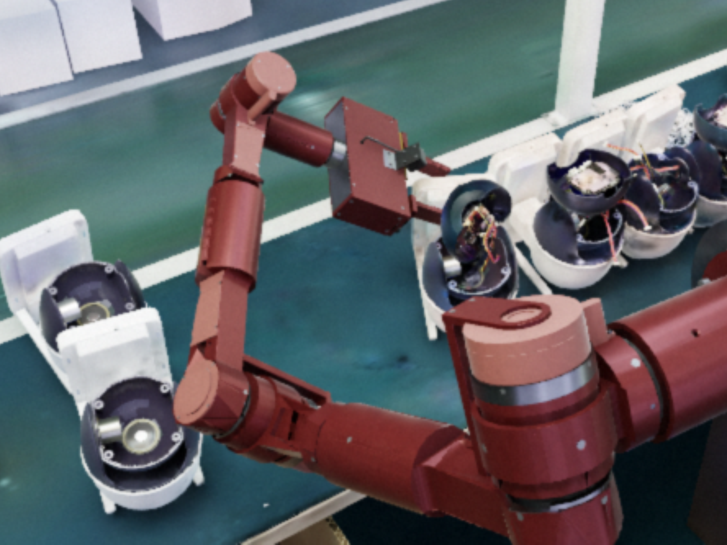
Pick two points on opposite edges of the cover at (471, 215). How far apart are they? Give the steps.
Actual size: about 9.6 cm
Opposite edges: (446, 248), (496, 183)
Size in pixels = sqrt((496 - 446)^2 + (248 - 183)^2) = 82 px
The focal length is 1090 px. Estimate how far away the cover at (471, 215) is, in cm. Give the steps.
Distance from the camera = focal length * actual size / size in pixels = 1090 * 9.6 / 82 = 127.6 cm
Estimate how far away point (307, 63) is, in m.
1.906
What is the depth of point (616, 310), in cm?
143.5
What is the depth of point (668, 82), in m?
1.873
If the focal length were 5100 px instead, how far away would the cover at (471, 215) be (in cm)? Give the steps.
Distance from the camera = focal length * actual size / size in pixels = 5100 * 9.6 / 82 = 597.1 cm
